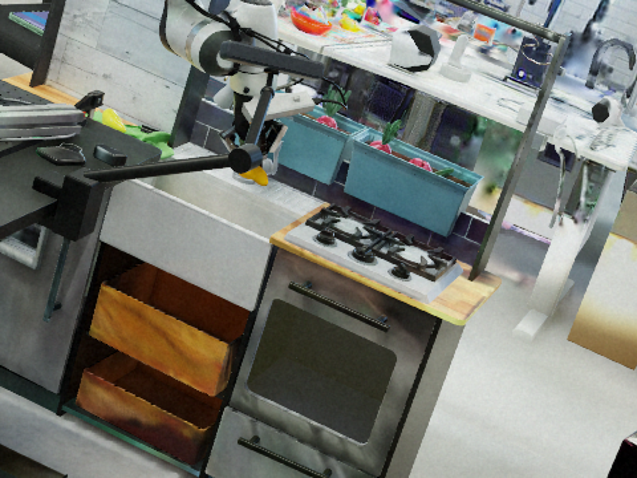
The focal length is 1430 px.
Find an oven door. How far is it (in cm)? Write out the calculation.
Pixel: (354, 365)
Opposite edges: (253, 329), (408, 396)
Span in the image = √((408 - 253)² + (396 - 329)²) = 169 px
Real span ≈ 33.1 cm
Depth = focal length · real span / span in the image = 1430 · 33.1 / 169 = 280.1 cm
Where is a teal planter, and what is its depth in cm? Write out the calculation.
Pixel: (401, 198)
Opposite edges: (351, 158), (467, 207)
Span in the image = √((467 - 351)² + (207 - 158)²) = 126 px
Real span ≈ 25.1 cm
Depth = focal length · real span / span in the image = 1430 · 25.1 / 126 = 284.9 cm
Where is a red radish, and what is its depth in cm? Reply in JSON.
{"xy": [388, 134], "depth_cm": 283.1}
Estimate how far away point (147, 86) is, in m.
2.963
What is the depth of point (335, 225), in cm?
277.2
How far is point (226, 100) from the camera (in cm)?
286.7
